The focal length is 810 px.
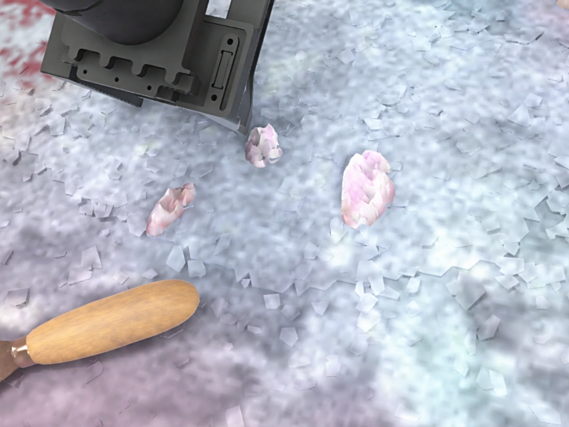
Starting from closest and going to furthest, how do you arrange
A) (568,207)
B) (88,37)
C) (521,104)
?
(88,37) < (568,207) < (521,104)

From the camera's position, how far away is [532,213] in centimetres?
45.4

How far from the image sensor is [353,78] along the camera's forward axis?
0.516 m

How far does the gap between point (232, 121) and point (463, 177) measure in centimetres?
14.0

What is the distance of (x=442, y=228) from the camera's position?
1.489 feet

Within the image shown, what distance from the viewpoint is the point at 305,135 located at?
49.5 centimetres

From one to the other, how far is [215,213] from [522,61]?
215 mm

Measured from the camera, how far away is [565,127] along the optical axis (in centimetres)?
48.2

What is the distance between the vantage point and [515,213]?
454 mm

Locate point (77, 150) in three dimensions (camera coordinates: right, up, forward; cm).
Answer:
(-13.3, 4.0, 51.6)

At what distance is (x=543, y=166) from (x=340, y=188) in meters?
0.117

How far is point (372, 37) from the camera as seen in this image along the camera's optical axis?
53.1cm

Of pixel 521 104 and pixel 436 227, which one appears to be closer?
pixel 436 227

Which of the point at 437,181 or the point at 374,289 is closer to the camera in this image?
the point at 374,289

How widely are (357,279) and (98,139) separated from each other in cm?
19.5

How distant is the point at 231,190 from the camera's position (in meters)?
0.484

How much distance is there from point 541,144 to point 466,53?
3.24 inches

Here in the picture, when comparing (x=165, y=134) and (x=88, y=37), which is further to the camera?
(x=165, y=134)

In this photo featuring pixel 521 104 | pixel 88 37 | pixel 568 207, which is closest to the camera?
pixel 88 37

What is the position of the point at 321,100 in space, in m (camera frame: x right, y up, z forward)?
(0.023, 0.071, 0.509)

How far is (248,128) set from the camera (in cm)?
49.9

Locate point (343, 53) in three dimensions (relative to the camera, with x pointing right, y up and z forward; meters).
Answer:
(0.038, 0.103, 0.524)

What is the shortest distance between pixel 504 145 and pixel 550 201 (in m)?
0.044
